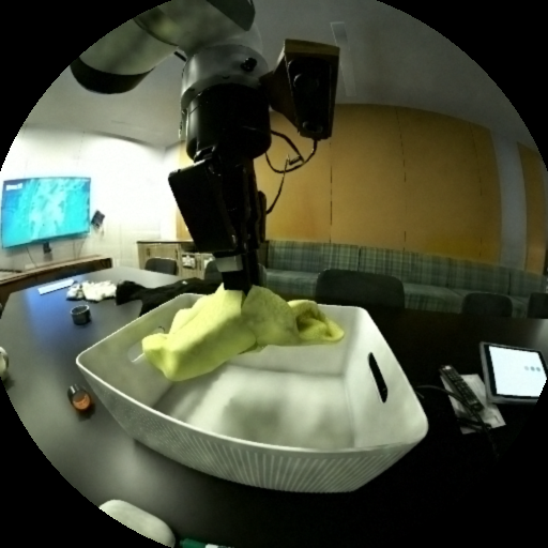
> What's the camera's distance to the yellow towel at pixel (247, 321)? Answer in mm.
139
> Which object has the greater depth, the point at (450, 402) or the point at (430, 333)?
point at (430, 333)
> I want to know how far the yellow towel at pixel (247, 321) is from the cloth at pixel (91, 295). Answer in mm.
1025
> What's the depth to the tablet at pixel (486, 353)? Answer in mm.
268
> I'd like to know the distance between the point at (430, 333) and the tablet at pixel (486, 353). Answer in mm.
266
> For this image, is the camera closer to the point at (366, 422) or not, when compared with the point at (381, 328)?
Yes.
